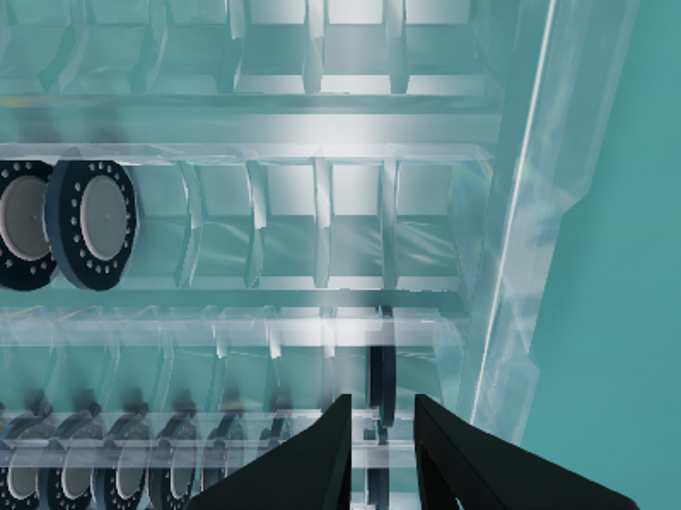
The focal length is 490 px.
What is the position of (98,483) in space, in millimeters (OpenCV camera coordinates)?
(-84, 80, 172)

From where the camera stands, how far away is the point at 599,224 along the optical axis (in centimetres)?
15.7

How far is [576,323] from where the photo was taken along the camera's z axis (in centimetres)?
17.8

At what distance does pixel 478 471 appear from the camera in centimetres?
7.6

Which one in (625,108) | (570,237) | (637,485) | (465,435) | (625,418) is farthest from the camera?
(637,485)

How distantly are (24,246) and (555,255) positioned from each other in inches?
6.28

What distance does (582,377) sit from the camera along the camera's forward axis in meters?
0.192

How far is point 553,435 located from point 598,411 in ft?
0.071

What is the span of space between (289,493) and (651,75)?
0.141m

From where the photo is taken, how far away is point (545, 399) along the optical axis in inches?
7.84

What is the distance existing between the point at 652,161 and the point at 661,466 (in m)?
0.156

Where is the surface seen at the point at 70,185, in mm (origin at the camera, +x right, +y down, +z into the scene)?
(-64, -17, 120)

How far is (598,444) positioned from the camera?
0.213 m

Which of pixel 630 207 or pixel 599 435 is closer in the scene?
pixel 630 207

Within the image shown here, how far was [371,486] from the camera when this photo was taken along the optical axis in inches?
6.90

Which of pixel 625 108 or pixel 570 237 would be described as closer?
pixel 625 108

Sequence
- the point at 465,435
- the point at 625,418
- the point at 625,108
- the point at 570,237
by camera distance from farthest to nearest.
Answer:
the point at 625,418 → the point at 570,237 → the point at 625,108 → the point at 465,435

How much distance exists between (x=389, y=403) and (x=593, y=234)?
8.7cm

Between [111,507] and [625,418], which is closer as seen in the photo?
[111,507]

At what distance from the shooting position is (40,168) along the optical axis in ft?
0.456

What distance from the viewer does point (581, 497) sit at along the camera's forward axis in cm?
6.6

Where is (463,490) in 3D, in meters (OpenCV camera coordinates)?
(0.022, 0.041, 0.084)
